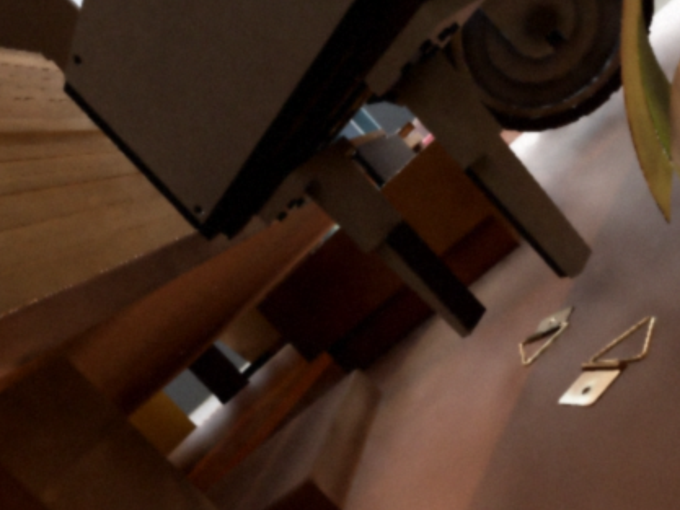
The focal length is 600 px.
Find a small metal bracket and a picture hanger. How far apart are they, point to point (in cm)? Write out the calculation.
Small metal bracket: at (548, 329), depth ~ 19.7 cm
Picture hanger: at (600, 373), depth ~ 15.0 cm
Offset across the image ~ 1.2 cm
Depth offset = 19.7 - 15.0 = 4.7 cm
Straight-line distance = sqrt(offset across the image**2 + depth offset**2) = sqrt(1.2**2 + 4.7**2) = 4.9 cm
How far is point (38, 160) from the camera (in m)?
0.36
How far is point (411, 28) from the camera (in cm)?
15.0
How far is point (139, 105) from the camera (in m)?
0.21
